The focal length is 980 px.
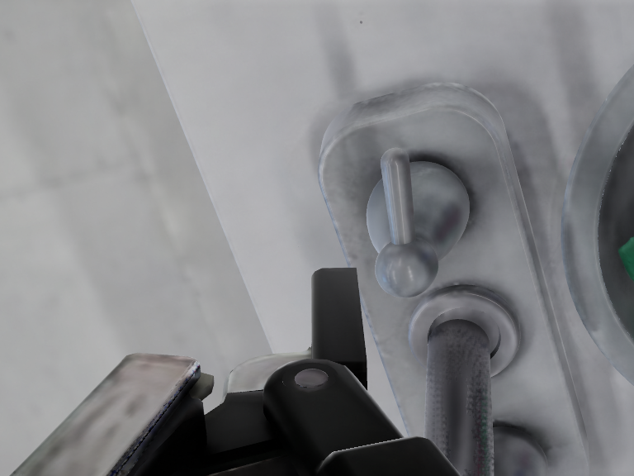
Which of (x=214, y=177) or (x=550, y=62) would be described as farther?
(x=214, y=177)

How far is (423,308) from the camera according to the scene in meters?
0.307

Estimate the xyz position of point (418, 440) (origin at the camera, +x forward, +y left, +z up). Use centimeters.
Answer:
(9.9, -1.0, -2.0)

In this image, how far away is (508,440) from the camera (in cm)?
31.8

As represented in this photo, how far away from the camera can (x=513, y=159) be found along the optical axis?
0.303 m

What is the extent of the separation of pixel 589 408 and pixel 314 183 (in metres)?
0.125

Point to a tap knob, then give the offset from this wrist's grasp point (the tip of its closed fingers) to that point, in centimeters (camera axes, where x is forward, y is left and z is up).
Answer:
[428,222], offset (9.7, 0.1, 1.7)

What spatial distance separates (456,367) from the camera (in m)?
0.285

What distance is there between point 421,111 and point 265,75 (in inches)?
2.07

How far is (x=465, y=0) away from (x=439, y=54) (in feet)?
0.057

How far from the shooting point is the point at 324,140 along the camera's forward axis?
0.982 ft

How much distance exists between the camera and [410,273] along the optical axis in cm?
25.0

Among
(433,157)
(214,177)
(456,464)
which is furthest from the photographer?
(214,177)

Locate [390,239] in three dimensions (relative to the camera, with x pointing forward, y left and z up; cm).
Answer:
(26.1, -2.0, 0.0)

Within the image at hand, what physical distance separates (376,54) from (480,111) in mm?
37

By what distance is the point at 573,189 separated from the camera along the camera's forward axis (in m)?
0.304

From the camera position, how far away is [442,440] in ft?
0.841

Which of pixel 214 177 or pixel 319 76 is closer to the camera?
pixel 319 76
